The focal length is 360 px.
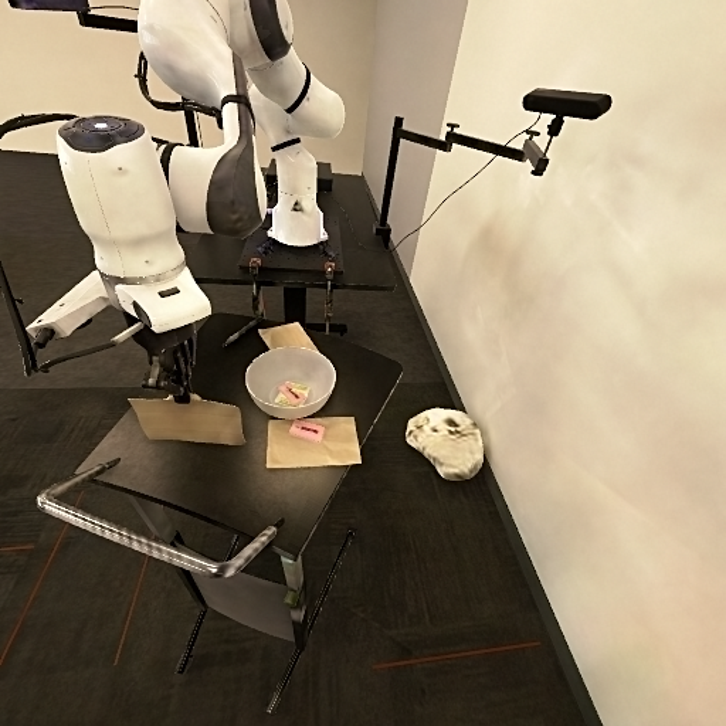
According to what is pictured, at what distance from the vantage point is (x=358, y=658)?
1.195m

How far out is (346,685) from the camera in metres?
1.142

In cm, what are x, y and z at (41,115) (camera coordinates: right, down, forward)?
(-32.2, -24.8, 35.9)

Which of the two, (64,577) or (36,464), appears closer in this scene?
(64,577)

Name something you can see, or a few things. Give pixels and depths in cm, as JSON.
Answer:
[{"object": "crumpled bag", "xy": [448, 453], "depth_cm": 165.9}, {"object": "brown paper", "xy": [165, 413], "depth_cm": 57.3}, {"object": "grey bowl", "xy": [304, 370], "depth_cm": 76.8}]

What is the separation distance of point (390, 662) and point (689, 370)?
48.79 inches

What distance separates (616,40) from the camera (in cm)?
101.3

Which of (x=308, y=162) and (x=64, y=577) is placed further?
(x=64, y=577)

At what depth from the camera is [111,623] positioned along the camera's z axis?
1.198 m

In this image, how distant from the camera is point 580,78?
114.3cm

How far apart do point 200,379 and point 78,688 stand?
1126 millimetres

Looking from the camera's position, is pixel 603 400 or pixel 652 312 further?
pixel 603 400

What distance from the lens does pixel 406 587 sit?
1367mm

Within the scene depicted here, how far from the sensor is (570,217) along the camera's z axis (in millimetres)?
1189

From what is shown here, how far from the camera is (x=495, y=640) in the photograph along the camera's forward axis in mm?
1272

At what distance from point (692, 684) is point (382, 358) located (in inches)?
40.64

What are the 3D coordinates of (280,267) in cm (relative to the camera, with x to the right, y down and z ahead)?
(-24.1, -27.8, 104.2)

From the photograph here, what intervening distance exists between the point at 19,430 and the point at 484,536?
2195 millimetres
